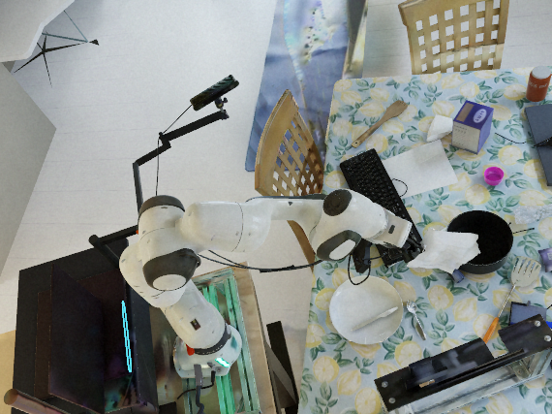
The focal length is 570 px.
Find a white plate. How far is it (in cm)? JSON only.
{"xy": [353, 299], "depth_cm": 175.1}
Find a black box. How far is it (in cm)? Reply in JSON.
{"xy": [85, 311], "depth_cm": 161.3}
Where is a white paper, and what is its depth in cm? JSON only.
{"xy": [417, 161], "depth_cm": 196.2}
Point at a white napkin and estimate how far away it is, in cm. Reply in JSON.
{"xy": [465, 244], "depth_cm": 143.9}
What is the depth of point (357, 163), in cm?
199.9
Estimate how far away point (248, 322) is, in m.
1.837
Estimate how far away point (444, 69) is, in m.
2.331
